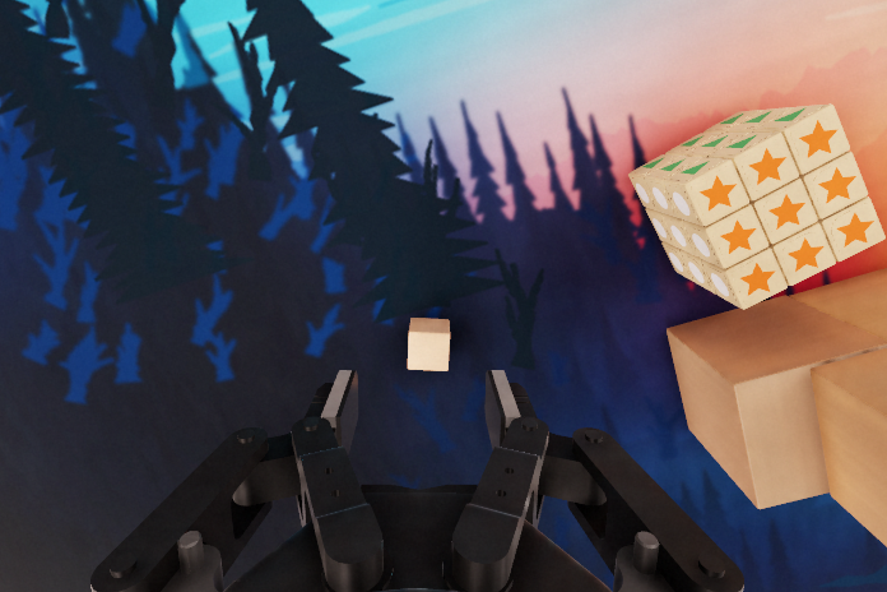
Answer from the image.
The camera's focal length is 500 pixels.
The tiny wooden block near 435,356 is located 40mm from the end effector's fingertips.
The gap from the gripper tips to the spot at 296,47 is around 162mm.
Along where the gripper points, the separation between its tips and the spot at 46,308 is 63mm.
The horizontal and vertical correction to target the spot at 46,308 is 194mm to the left and 15mm up.
